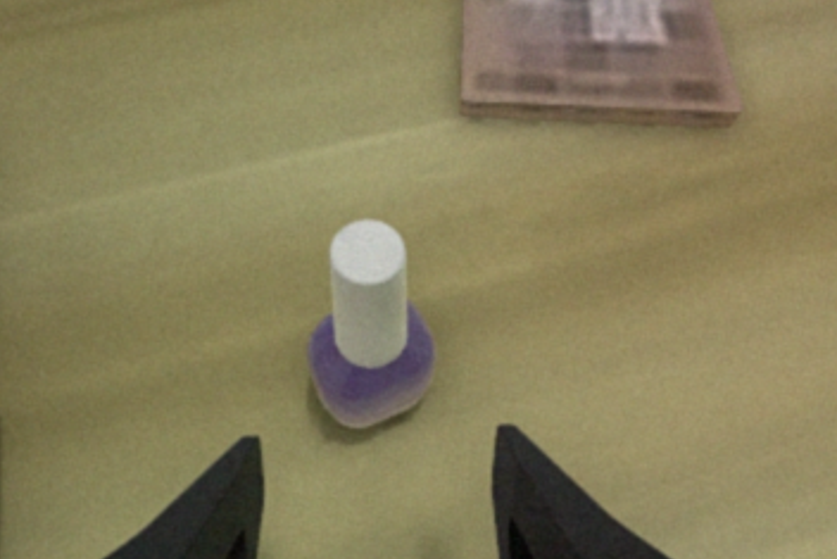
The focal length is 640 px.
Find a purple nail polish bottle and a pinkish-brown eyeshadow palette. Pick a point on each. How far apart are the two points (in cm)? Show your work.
Purple nail polish bottle: pixel (391, 388), depth ≈ 15.5 cm
Pinkish-brown eyeshadow palette: pixel (655, 32), depth ≈ 24.6 cm
Offset across the image ≈ 15.5 cm
Depth offset = 24.6 - 15.5 = 9.1 cm
Total distance = √(offset across the image² + depth offset²) = √(15.5² + 9.1²) = 18.0 cm
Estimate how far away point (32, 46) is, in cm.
25.3
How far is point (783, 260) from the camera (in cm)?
20.7
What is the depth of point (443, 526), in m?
0.17
